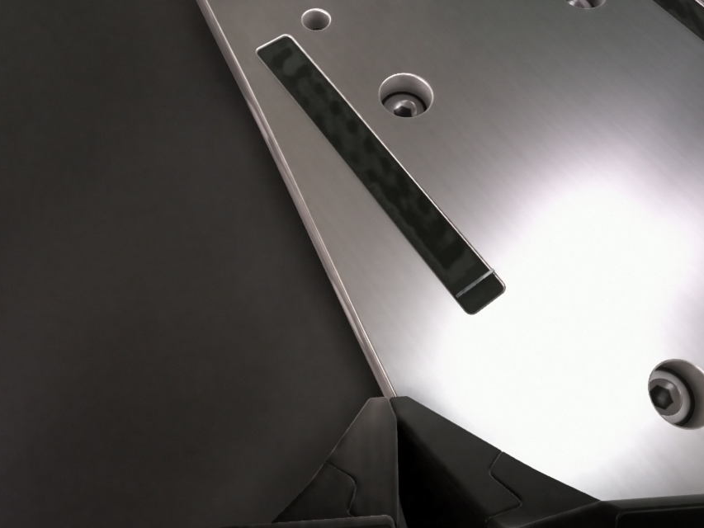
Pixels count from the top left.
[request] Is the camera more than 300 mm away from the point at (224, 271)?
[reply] No
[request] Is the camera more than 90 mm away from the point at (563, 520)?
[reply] No
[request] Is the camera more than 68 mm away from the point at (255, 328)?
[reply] Yes
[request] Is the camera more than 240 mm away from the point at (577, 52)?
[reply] No
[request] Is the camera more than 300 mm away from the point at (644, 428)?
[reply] No
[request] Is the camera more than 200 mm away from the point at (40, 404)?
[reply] No
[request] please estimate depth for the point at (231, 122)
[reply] Its depth is about 158 mm.
